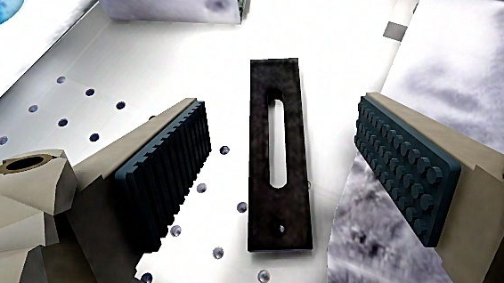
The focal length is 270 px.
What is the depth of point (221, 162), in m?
0.152
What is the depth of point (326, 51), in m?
0.182
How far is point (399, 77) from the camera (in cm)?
16.5
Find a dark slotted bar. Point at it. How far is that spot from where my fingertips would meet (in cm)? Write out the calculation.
Where the fingertips would meet: pixel (281, 120), depth ≈ 10.2 cm
Dark slotted bar: pixel (276, 82), depth ≈ 16.0 cm
Ahead = object depth - fingertip depth = 16.0 - 10.2 = 5.8 cm
Right of the fingertips ≈ -0.1 cm
Down from the fingertips ≈ -3.3 cm
Straight-line distance = √(ahead² + right² + down²) = √(5.8² + (-0.1)² + (-3.3)²) = 6.7 cm
